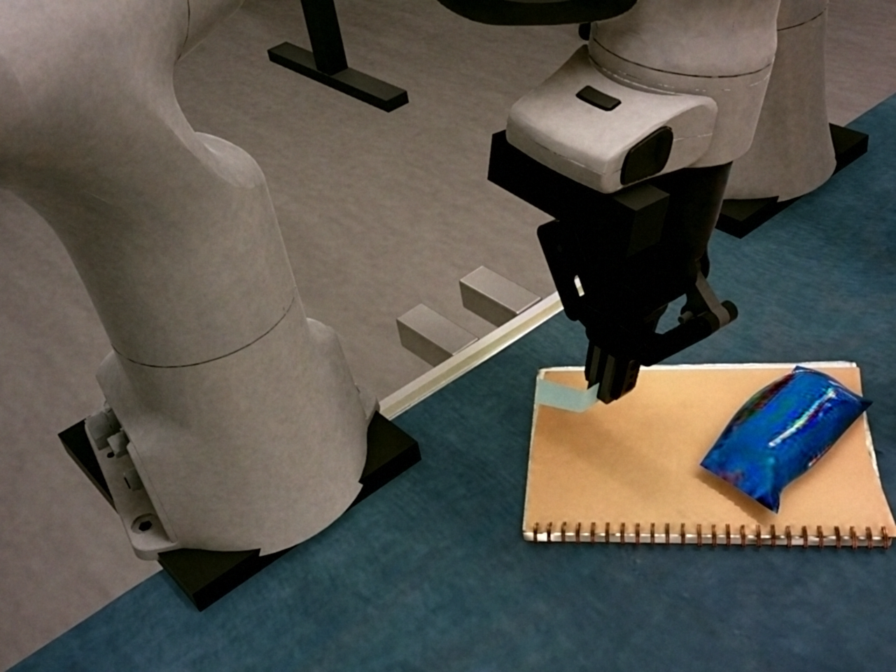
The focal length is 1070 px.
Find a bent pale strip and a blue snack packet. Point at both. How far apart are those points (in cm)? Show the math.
Bent pale strip: at (553, 396), depth ≈ 63.1 cm
Blue snack packet: at (817, 421), depth ≈ 63.5 cm
Difference across the image ≈ 15.8 cm
Depth difference = 63.5 − 63.1 = 0.4 cm
Distance = √(difference across the image² + depth difference²) = √(15.8² + 0.4²) = 15.8 cm
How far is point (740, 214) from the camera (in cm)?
84.8
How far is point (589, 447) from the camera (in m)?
0.681
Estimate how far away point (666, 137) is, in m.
0.478
